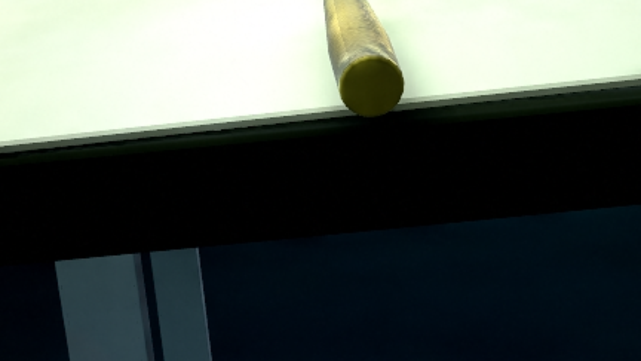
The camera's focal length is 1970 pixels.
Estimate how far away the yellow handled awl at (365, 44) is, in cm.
54.9
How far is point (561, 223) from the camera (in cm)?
231.1
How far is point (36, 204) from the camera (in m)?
0.55
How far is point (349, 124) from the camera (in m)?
0.55
